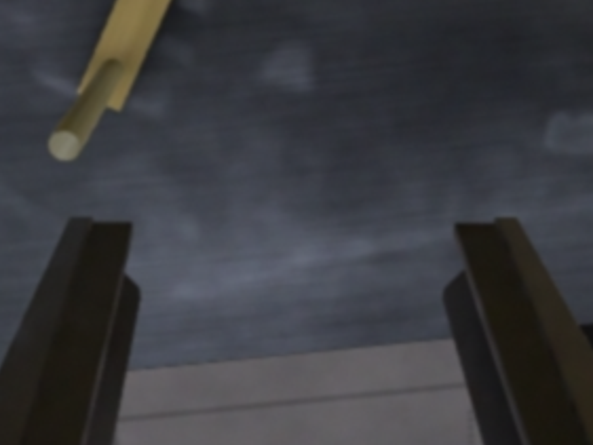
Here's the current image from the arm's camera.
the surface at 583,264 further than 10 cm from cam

yes

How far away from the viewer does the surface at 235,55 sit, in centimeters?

30.6 cm

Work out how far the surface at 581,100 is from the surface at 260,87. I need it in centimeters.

13.6 cm

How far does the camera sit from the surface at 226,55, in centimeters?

30.6 cm

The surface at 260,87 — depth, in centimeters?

31.2 cm

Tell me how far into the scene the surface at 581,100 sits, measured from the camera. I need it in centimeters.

32.5 cm

